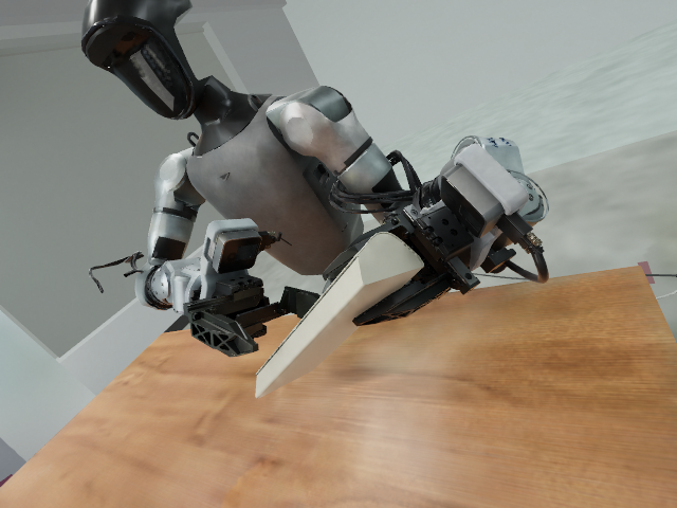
Checking: how far is pixel 378,229 from the pale grey oblong block at 328,329?
=> 8.9 cm
Pixel 104,6 is how far from the camera?
=> 35.3 cm
Which one is more distant from the lens: the pale grey oblong block at 328,329 or pixel 274,220?
=> pixel 274,220
depth check: pixel 240,305 beyond pixel 471,196? (Y/N)
=> Y
Is pixel 378,229 nearer than 10 cm to the camera or not? (Y/N)
=> N
Estimate the distance from the camera to pixel 314,347.
=> 24.2 cm
